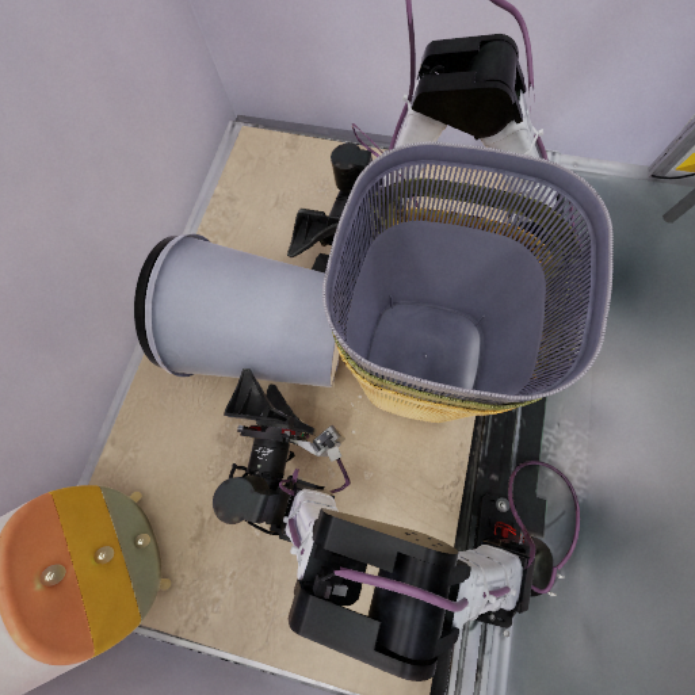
<question>I'd like the distance from the camera to point <466, 431>.</question>
<answer>61.3 cm</answer>
<question>How much farther from the viewer is point <58, 686> than the multicoloured rounded cylinder near <49, 600>?</question>
<answer>7.6 cm</answer>
<question>Which has more distance from the camera: the yellow basket near <446, 408> or the grey container near <407, 283>?</question>
<answer>the grey container</answer>
